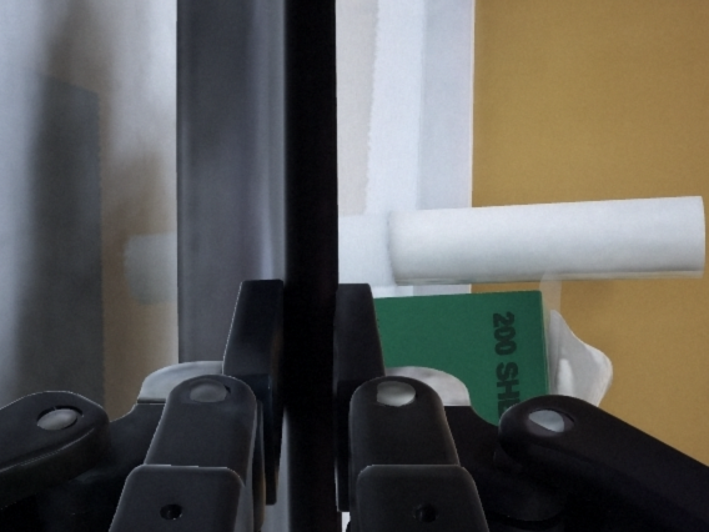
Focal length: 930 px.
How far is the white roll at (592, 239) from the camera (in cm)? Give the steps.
Actual span ≈ 21.1 cm
Opposite edges: (389, 245), (705, 236)
Apparent span = sqrt((705 - 389)^2 + (245 - 236)^2) = 316 px
Distance = focal length * actual span / apparent span = 930 * 21.1 / 316 = 62.1 cm
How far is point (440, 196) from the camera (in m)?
0.790
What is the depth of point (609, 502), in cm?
10.3
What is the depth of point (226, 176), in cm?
21.1
